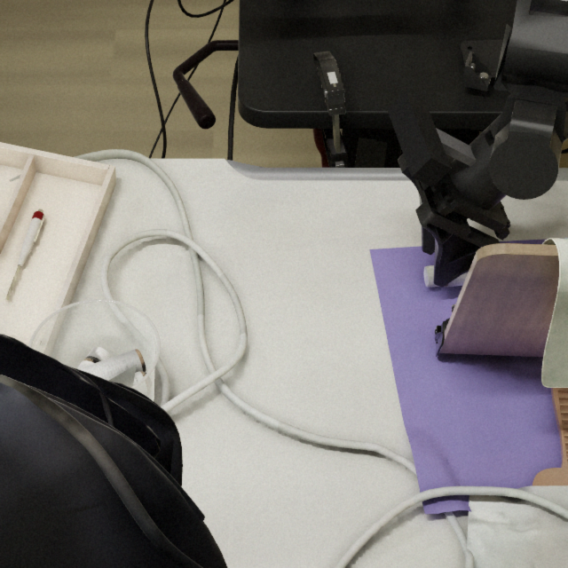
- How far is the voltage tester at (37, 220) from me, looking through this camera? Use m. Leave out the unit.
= 1.30
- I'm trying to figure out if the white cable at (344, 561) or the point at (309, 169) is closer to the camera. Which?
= white cable at (344, 561)
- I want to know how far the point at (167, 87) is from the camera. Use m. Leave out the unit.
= 2.61
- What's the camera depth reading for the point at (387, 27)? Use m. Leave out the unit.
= 1.53
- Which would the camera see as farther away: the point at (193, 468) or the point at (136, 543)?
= point at (193, 468)
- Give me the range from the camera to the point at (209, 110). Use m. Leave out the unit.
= 1.44
